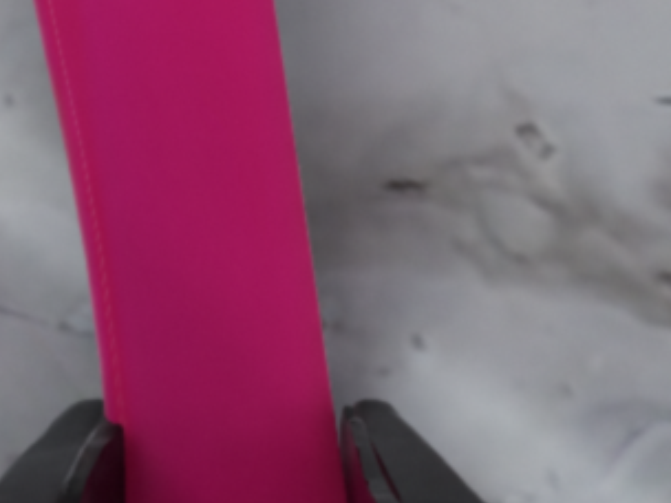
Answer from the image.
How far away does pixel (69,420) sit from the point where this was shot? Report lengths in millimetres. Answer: 136
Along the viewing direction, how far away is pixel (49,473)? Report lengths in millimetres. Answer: 118
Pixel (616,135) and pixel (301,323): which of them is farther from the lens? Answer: pixel (616,135)
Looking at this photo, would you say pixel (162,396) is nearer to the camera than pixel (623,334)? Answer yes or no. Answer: yes
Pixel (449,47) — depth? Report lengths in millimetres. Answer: 196
